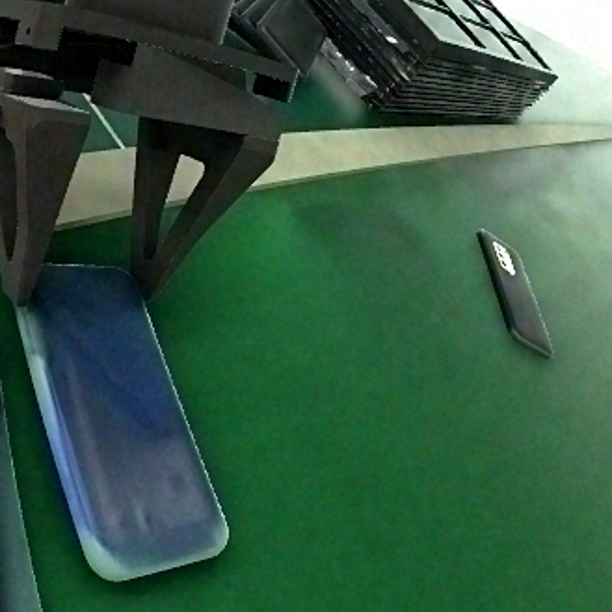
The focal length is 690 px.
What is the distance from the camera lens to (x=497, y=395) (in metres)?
0.427

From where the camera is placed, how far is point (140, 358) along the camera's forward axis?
0.810 ft

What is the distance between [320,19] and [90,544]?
0.507 metres

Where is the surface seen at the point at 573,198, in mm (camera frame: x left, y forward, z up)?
(-360, 873, 148)

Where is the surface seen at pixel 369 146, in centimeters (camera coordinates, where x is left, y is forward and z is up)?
(-4.8, 51.5, 12.2)

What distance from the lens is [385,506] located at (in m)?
0.303

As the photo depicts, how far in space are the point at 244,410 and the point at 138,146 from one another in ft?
0.388

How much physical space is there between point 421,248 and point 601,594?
263 millimetres

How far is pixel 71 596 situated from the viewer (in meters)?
0.191

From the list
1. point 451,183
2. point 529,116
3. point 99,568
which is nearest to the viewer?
point 99,568

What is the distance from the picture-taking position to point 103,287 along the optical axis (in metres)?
0.255

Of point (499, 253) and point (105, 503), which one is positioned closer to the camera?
point (105, 503)

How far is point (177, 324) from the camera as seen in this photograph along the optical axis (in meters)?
0.290

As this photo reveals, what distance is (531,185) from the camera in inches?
30.12

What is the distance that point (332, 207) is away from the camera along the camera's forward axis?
432 mm

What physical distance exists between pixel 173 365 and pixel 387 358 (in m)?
0.139

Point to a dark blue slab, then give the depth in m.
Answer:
[134, 436], 0.225 m

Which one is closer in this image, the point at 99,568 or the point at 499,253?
the point at 99,568
